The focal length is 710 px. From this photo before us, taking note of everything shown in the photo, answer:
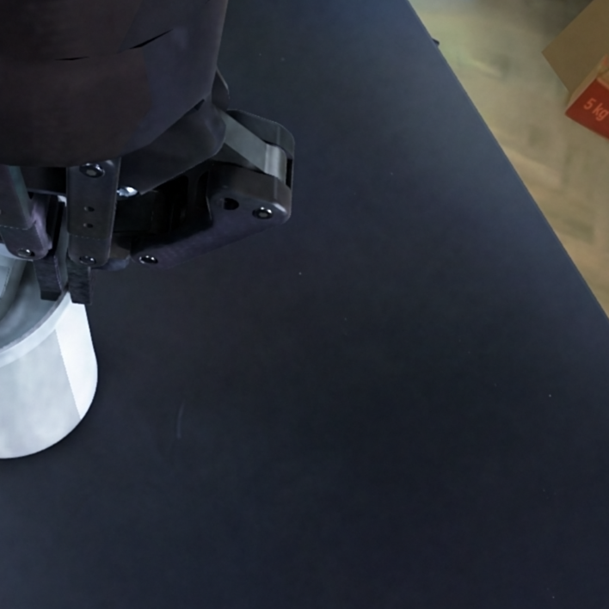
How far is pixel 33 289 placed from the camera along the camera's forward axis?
268mm

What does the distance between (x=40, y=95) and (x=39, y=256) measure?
0.364 feet

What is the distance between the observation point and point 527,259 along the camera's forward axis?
48.9 cm

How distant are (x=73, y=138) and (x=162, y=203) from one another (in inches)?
3.64

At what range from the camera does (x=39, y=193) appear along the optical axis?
20.3 cm

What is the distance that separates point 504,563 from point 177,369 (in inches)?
8.51

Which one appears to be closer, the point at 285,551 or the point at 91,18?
the point at 91,18

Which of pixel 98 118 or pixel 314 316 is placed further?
pixel 314 316

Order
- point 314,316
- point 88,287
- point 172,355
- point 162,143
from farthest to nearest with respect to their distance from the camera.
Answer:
point 314,316 → point 172,355 → point 88,287 → point 162,143

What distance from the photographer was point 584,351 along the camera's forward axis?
470mm

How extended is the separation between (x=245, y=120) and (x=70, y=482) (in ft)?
0.801

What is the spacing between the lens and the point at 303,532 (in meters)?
0.382

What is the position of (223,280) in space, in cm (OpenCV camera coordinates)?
(-4.8, -1.4, 42.8)

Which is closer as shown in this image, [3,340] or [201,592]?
[3,340]

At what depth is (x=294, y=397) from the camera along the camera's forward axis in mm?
410

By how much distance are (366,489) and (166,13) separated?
1.072 feet

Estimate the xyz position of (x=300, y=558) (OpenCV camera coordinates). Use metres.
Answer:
(-0.002, 0.135, 0.376)

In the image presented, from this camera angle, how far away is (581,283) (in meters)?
0.492

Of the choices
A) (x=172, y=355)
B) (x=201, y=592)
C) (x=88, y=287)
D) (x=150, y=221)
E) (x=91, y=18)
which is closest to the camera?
(x=91, y=18)

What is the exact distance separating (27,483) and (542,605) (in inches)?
11.29

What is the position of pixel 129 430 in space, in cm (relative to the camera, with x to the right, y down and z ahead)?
(-9.3, 6.7, 38.2)

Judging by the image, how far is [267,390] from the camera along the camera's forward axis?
1.339 feet

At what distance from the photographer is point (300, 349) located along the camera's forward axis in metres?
0.423
